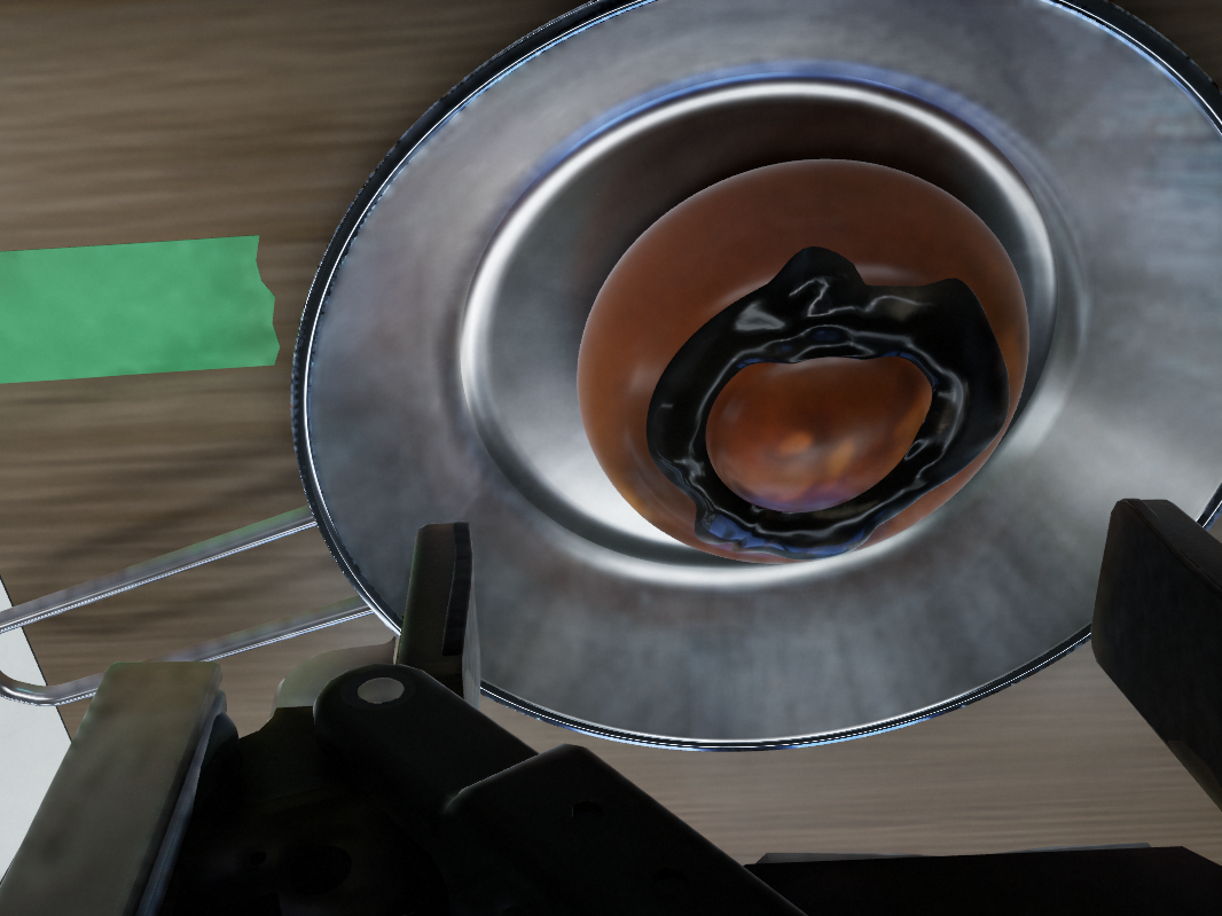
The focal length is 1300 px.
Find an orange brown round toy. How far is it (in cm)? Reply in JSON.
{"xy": [855, 404], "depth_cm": 17.1}
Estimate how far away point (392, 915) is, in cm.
11.9
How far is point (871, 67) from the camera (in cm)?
17.1
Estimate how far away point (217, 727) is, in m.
0.112
